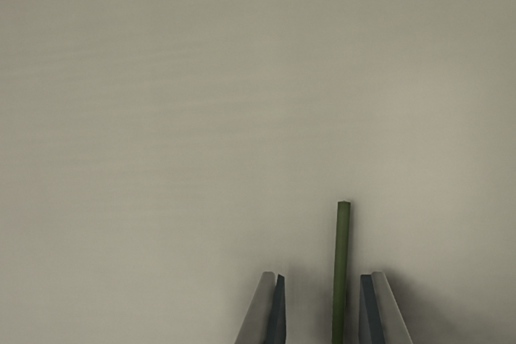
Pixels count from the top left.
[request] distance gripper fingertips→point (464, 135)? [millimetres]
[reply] 64
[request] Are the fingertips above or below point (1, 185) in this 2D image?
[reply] below
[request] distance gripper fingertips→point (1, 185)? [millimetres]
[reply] 142
